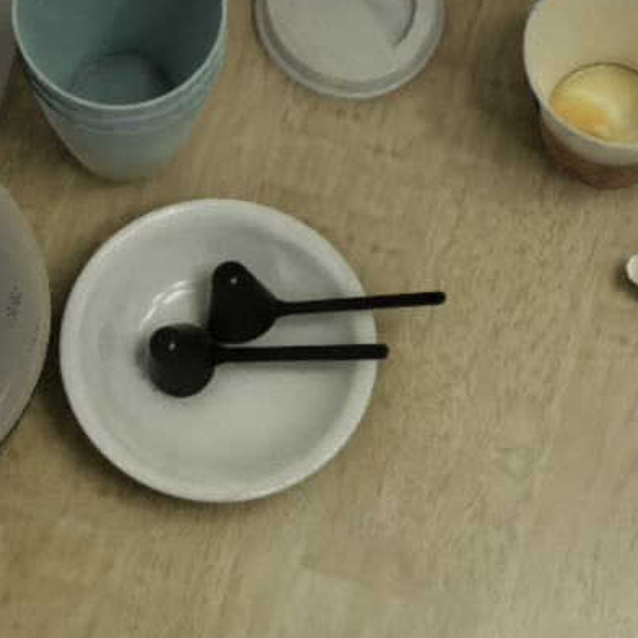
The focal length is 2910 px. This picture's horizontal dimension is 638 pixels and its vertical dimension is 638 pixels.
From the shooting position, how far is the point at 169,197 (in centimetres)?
135.3

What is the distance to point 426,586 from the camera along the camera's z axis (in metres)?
1.31

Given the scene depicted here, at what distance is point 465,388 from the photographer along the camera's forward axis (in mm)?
1336

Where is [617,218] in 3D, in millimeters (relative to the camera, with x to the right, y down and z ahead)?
(140, -47, 1361)

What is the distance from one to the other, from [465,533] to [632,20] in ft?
0.81

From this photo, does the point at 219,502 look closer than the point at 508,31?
Yes

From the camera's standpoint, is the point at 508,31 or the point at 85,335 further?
the point at 508,31

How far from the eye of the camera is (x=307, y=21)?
1362mm

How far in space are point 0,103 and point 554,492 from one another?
0.32 metres

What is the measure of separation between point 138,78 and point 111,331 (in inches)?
4.62

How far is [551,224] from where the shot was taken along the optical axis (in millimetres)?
1358

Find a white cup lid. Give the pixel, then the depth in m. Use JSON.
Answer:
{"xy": [367, 36], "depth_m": 1.362}

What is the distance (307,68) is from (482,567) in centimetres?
24.6

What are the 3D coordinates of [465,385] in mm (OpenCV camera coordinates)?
(67, 31, 1336)

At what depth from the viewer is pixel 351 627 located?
130.5 centimetres

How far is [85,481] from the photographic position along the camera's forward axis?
4.319 ft

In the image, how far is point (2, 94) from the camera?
136.1 centimetres

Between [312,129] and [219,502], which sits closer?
[219,502]
